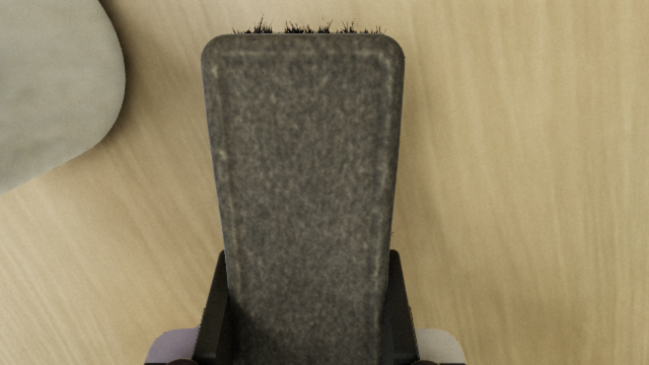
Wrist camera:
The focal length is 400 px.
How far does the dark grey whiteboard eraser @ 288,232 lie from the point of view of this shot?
10.9 cm
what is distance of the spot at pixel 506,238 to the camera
20.2 cm
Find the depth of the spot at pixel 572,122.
18.0 cm
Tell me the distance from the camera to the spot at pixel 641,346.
22.7 cm
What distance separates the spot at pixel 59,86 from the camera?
12.8 cm
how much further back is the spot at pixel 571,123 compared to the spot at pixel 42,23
5.8 cm
